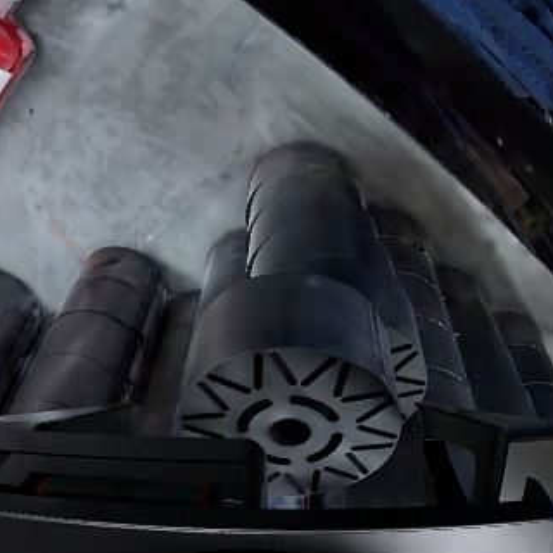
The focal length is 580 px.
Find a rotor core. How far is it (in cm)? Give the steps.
Position in the image: (310, 403)
Opposite edges: (185, 383), (395, 383)
Apparent size = 395 - 185 = 210 px
Actual size ~ 6.7 cm
Depth = focal length * actual size / apparent size = 580 * 6.7 / 210 = 18.5 cm
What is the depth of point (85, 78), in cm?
34.6
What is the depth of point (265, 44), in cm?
33.6
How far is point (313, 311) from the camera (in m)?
0.181
